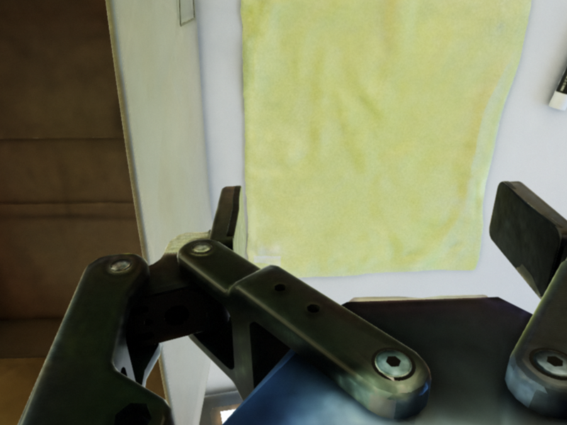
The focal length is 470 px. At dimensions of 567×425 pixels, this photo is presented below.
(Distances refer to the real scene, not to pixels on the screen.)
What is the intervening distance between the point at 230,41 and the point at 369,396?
1.642 ft

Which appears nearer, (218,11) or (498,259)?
(218,11)

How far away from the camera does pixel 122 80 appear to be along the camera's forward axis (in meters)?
0.279

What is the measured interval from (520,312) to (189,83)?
17.42 inches

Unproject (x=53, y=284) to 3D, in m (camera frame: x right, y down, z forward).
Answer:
(-0.319, 0.100, 0.650)

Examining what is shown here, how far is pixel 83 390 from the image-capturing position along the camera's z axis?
0.076 metres

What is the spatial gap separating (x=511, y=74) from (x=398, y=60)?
13.0cm

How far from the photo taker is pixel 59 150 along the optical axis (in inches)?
22.25

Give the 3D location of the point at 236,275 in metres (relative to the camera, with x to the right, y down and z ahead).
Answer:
(-0.010, 0.014, 0.103)

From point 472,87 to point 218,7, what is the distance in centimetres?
29.7

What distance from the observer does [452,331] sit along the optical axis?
0.090 m

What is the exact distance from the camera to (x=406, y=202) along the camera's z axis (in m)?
0.596

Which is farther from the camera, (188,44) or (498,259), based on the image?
(498,259)

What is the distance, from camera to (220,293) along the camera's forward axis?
10.1cm

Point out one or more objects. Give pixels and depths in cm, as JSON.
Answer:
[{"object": "yellow towel", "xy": [375, 168], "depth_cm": 57.4}, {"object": "black marker pen", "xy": [562, 92], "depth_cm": 52.5}]

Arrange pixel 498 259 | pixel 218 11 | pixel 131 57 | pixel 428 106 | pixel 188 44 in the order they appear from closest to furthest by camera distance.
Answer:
1. pixel 131 57
2. pixel 188 44
3. pixel 218 11
4. pixel 428 106
5. pixel 498 259

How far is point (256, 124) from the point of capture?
1.813 ft

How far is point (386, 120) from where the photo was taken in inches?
21.51
